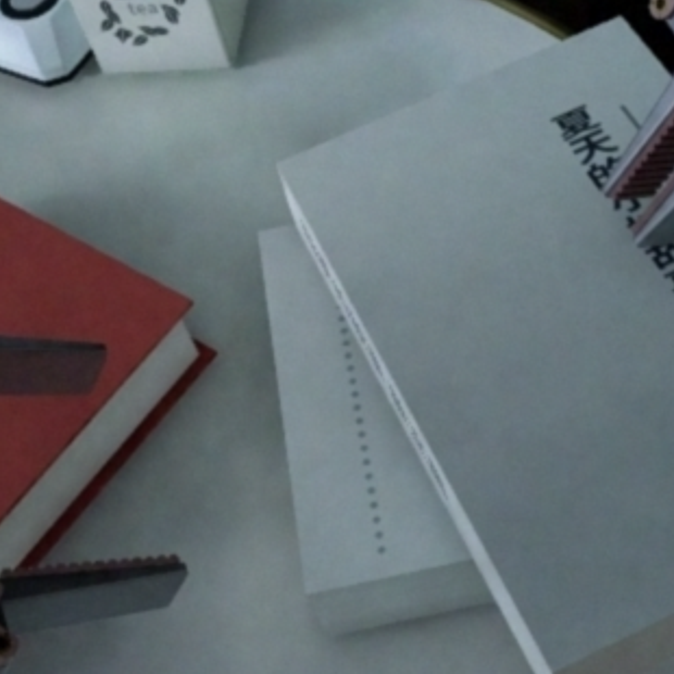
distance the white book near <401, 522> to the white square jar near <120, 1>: 314 mm.
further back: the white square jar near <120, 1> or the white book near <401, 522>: The white square jar.
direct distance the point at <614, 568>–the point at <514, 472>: 46 mm.
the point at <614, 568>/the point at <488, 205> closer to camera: The point at <614, 568>.
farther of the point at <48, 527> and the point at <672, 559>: The point at <48, 527>.
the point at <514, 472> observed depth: 422 mm.
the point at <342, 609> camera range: 471 mm.
